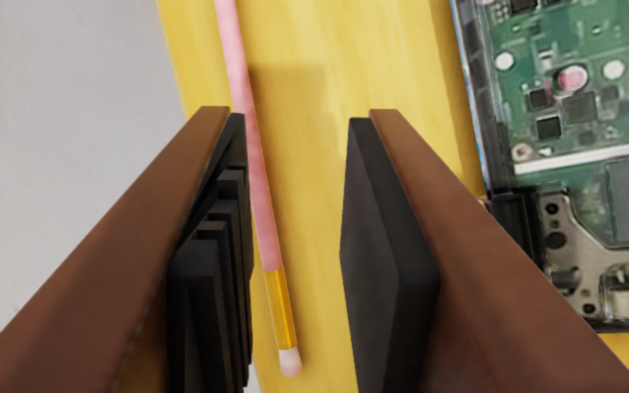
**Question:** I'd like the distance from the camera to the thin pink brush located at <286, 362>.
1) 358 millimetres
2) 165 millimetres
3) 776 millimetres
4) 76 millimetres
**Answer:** 2) 165 millimetres

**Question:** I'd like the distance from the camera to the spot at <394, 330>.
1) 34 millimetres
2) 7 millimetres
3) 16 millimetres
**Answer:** 1) 34 millimetres

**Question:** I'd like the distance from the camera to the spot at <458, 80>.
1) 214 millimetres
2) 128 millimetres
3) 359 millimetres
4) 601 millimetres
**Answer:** 2) 128 millimetres

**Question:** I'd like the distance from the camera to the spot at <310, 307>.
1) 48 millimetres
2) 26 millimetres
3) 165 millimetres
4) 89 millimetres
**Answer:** 3) 165 millimetres

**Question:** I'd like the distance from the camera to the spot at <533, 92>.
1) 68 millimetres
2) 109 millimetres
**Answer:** 2) 109 millimetres

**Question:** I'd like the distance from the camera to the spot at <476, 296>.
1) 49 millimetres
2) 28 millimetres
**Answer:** 2) 28 millimetres

